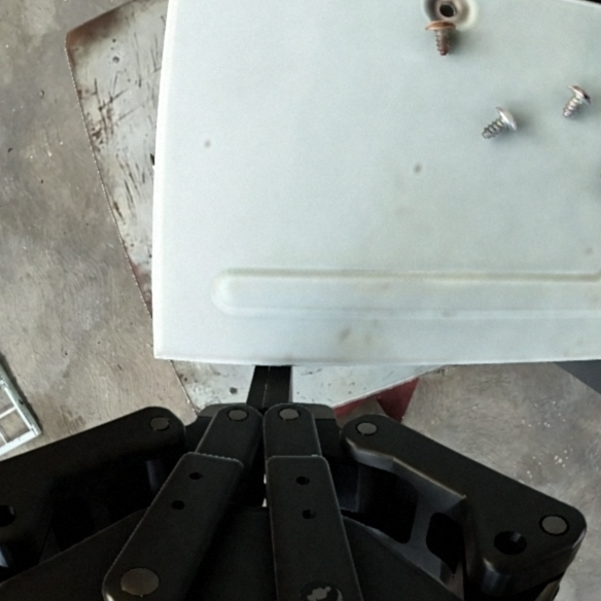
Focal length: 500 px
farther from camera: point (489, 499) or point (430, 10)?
Point (430, 10) is further away.
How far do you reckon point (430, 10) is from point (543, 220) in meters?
Just about 0.069 meters.
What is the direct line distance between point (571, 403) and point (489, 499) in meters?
I get 1.449 meters.
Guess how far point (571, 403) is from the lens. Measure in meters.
That's 1.294 meters.
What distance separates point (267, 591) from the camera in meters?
The camera is 0.070 meters from point (267, 591).
